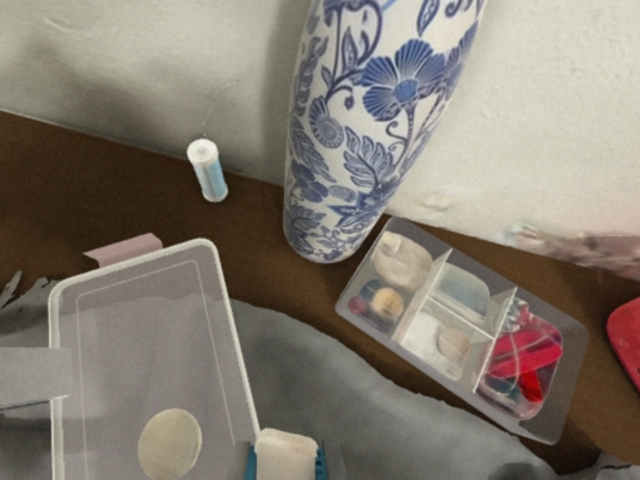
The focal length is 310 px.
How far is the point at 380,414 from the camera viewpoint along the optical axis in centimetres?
22.6

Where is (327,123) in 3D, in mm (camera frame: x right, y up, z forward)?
(2, 48, 133)

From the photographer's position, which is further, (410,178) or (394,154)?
(410,178)

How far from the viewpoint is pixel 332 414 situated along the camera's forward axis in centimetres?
22.6

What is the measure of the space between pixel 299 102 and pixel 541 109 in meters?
0.144

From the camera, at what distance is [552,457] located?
9.59 inches

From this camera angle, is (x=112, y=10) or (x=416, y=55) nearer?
(x=416, y=55)

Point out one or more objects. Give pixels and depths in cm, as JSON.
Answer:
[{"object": "off-white disc", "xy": [157, 443], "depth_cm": 13.4}, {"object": "grey divided organizer box", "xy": [441, 253], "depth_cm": 27.5}]

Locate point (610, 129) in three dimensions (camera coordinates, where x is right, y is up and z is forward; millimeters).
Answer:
(162, 62, 197)

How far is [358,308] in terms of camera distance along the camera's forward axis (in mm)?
253

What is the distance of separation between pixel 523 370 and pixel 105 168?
0.387 meters

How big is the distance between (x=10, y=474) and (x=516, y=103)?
36.0 centimetres

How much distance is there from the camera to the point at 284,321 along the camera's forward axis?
8.93 inches

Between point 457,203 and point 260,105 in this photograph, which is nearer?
point 260,105

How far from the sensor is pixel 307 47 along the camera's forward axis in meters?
0.122

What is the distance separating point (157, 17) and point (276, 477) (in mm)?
246

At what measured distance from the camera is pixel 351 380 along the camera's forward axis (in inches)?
8.76

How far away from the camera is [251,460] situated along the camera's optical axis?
106 mm
